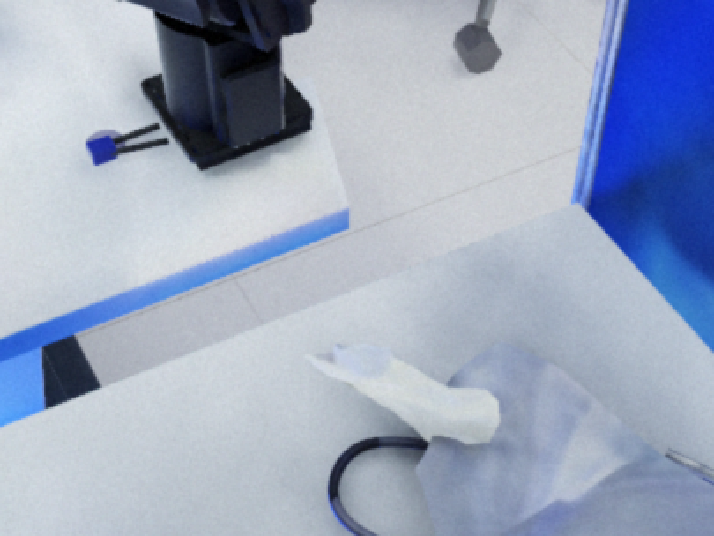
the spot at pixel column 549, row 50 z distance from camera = 6 feet
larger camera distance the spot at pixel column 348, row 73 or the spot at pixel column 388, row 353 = the spot at pixel column 348, row 73
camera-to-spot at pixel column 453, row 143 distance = 6 feet
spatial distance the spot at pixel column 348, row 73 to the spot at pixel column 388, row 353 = 5 feet
